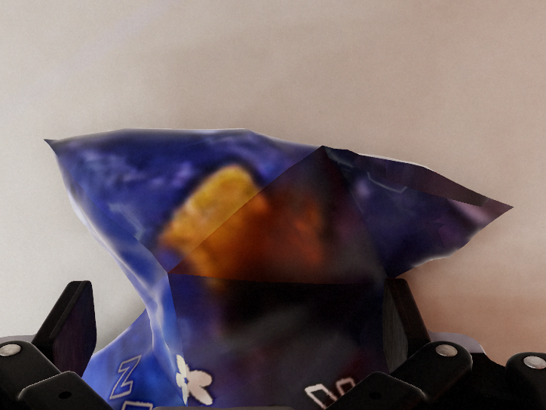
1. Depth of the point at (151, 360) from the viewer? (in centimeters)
It's about 19.0cm away.
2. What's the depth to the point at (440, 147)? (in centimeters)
Approximately 23.7cm.
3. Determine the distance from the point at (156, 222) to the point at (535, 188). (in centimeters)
Approximately 13.7cm.
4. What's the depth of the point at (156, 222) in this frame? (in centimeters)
Depth: 16.3cm.
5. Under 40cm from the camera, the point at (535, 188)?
Yes.
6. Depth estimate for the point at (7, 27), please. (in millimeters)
I'd say 242mm.
